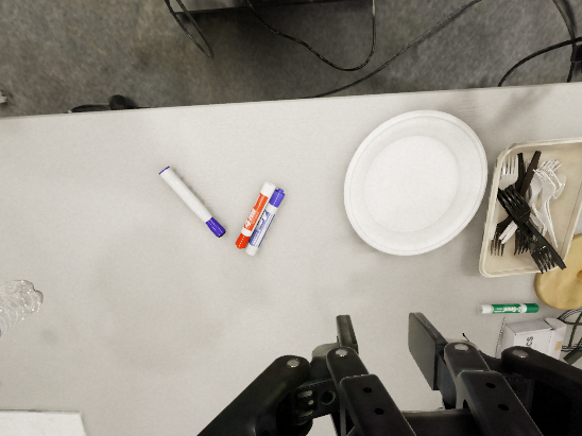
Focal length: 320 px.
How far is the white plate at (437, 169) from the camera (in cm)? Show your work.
Physical size ≈ 22.4 cm
Edge pixels: (415, 110), (415, 254)
Size in pixels = 254 − 110 = 144 px
Distance from the camera = focal length × physical size / size in pixels = 320 × 22.4 / 144 = 49.8 cm
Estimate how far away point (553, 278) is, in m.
0.603
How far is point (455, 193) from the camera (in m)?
0.527
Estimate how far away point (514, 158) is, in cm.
50.8
